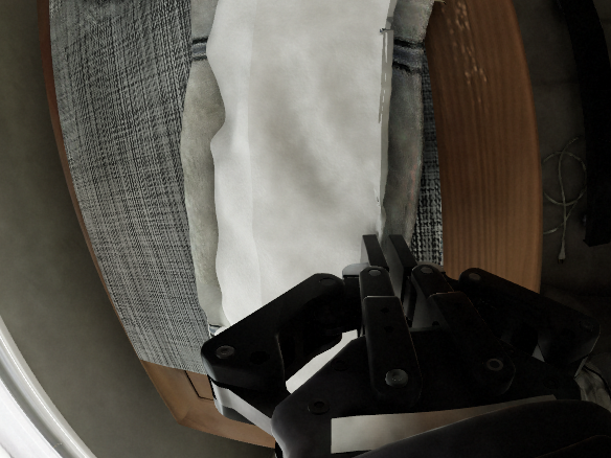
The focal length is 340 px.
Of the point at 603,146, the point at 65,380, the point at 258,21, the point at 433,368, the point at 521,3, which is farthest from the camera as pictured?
the point at 521,3

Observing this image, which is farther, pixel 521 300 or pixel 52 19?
pixel 52 19

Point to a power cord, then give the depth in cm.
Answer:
(560, 254), 72.3 cm

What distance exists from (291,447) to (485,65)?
0.197 metres

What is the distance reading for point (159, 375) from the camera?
36.1cm

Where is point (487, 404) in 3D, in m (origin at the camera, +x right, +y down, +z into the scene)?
(0.043, 0.043, 0.065)

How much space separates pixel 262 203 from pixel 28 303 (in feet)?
1.128

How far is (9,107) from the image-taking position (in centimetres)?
27.6

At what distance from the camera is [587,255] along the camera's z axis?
0.707 metres

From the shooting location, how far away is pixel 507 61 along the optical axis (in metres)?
0.150

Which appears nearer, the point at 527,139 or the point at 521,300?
the point at 521,300

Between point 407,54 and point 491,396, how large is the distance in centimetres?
16.5

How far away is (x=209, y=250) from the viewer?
0.240m

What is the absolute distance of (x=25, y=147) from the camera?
304 millimetres

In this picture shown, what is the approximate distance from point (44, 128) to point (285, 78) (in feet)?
1.219

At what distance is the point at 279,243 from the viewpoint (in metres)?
0.187

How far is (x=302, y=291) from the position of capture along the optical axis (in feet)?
0.376

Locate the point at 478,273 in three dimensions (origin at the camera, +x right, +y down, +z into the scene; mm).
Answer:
(67, 18, 118)
